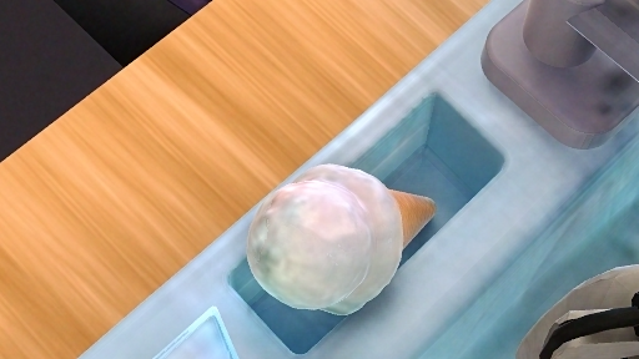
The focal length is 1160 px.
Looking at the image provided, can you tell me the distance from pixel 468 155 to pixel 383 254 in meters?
0.074

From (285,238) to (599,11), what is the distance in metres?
0.114

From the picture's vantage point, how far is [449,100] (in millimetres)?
379

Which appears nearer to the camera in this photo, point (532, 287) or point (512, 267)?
point (512, 267)

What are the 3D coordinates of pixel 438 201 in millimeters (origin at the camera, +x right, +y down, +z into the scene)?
(42, 8, 405)

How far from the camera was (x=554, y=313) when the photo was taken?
0.900 ft

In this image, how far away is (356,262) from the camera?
32.0 centimetres

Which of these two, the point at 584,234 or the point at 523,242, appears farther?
the point at 584,234

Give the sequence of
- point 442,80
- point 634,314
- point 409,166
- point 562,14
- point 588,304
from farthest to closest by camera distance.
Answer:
point 409,166, point 442,80, point 562,14, point 588,304, point 634,314

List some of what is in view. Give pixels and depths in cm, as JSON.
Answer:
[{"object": "toy ice cream cone", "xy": [307, 239], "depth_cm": 31.3}]

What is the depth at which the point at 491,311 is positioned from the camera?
375 millimetres

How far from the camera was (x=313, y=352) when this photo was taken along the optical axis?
0.343 meters

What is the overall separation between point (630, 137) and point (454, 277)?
0.077 meters

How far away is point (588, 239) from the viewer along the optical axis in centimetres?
40.6

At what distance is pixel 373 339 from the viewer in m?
0.345

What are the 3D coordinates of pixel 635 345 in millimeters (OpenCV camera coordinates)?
(65, 34, 239)

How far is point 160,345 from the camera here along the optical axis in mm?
343

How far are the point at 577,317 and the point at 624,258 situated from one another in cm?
18.4
